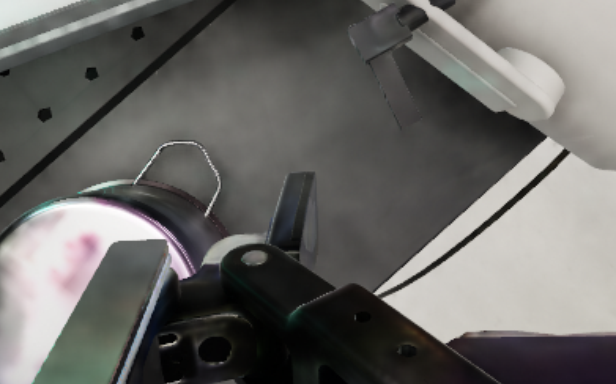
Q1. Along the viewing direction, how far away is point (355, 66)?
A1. It's roughly 280 mm from the lens.

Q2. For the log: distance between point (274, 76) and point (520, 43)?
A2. About 121 mm.

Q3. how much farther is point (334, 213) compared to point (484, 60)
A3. The gap is 96 mm.

